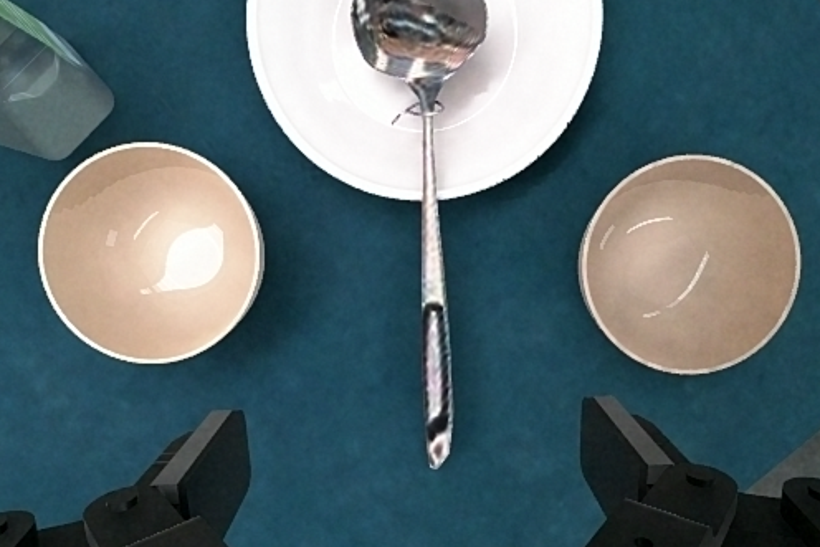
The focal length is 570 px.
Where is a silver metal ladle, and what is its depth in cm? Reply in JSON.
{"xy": [412, 45], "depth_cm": 34.8}
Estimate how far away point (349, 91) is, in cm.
35.1
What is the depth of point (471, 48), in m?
0.319
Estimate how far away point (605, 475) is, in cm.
12.7
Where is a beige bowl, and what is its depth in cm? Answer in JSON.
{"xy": [698, 286], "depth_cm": 35.7}
